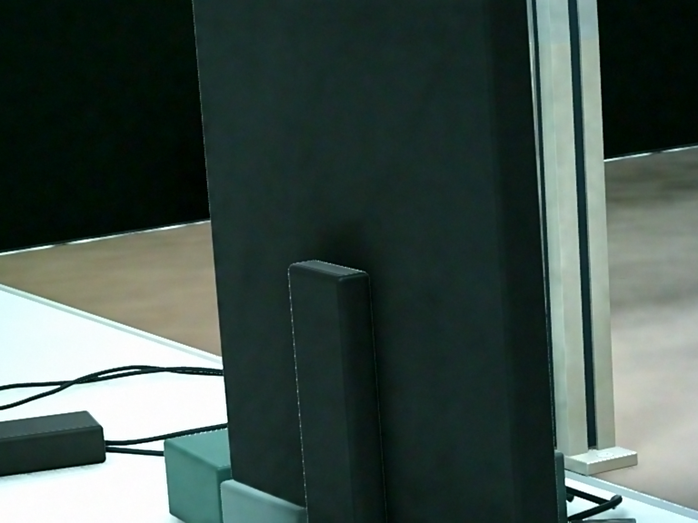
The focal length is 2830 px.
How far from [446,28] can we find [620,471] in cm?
64.4

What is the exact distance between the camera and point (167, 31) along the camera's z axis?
319.6 centimetres

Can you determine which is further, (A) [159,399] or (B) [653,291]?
(B) [653,291]

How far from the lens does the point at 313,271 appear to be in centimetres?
152.1

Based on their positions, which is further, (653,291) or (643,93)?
(643,93)

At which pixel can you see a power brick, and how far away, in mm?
(78, 436), 2106 mm

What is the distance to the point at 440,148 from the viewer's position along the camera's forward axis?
4.668 ft

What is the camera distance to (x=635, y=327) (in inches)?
96.85

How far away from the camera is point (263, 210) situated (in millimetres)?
1603

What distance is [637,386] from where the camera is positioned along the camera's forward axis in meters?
2.232

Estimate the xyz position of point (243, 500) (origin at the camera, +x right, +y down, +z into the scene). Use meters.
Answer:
(-0.067, 0.151, 1.789)

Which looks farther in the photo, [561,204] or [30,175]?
[30,175]

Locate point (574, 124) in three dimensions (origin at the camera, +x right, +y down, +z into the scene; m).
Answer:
(0.156, -0.094, 1.953)

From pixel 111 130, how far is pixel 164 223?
12.7 cm

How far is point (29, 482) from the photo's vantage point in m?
2.077

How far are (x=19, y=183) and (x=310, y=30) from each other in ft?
5.383

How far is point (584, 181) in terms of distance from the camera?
1.963m

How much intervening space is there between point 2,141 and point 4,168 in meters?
0.030
